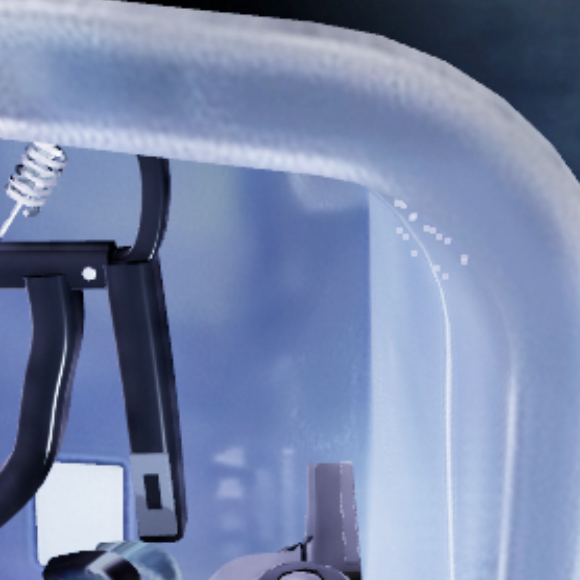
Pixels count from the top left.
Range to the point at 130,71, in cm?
13.5

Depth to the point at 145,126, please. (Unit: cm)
13.8

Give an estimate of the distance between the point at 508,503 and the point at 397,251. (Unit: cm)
13.2

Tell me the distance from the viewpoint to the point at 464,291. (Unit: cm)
17.1

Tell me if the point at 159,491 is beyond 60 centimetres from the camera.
No.

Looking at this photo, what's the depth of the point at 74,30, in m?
0.134

